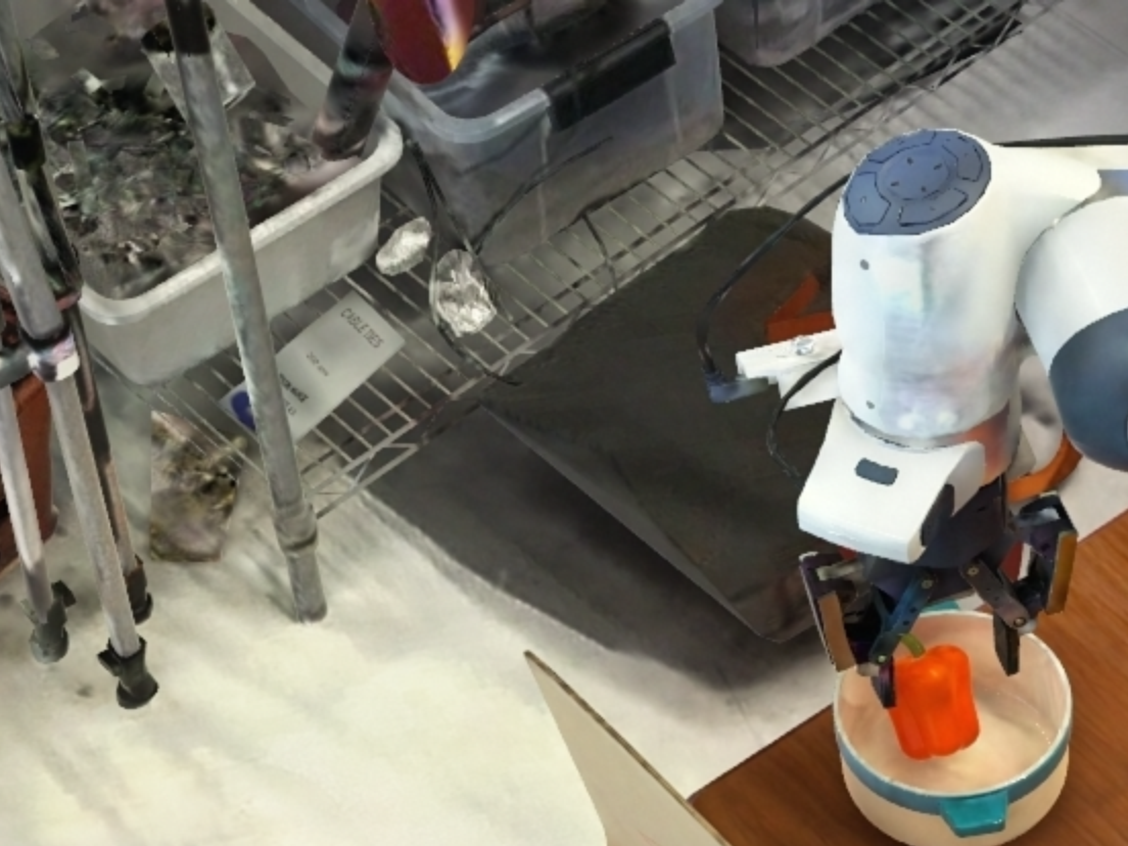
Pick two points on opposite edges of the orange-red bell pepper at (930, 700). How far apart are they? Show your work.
Actual size ≈ 6.2 cm
Opposite edges: (921, 641), (939, 755)
Apparent size = sqrt((939 - 921)^2 + (755 - 641)^2) = 115 px
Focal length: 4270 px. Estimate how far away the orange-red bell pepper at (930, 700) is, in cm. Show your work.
Distance from the camera = focal length * actual size / apparent size = 4270 * 6.2 / 115 = 230.2 cm
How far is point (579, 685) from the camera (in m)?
3.313
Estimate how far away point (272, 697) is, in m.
3.334
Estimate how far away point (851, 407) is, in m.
2.071
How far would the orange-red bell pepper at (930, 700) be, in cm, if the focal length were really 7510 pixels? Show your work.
Distance from the camera = focal length * actual size / apparent size = 7510 * 6.2 / 115 = 404.9 cm
